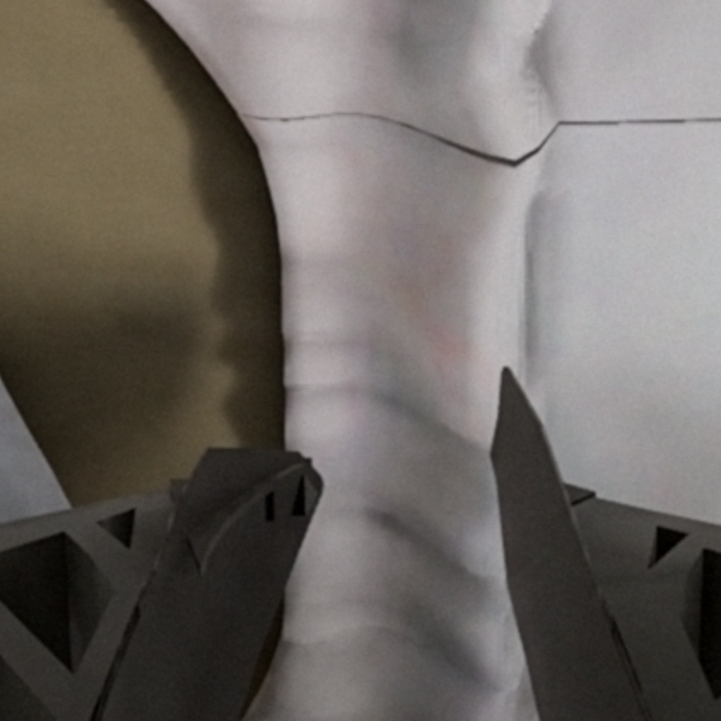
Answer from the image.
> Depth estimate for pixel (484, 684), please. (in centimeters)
18.0
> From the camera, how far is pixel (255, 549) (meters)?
0.123
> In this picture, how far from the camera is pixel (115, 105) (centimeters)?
17.0
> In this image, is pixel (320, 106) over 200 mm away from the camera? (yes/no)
no
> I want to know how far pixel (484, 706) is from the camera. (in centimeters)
18.0
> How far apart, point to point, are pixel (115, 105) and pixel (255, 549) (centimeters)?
6.2
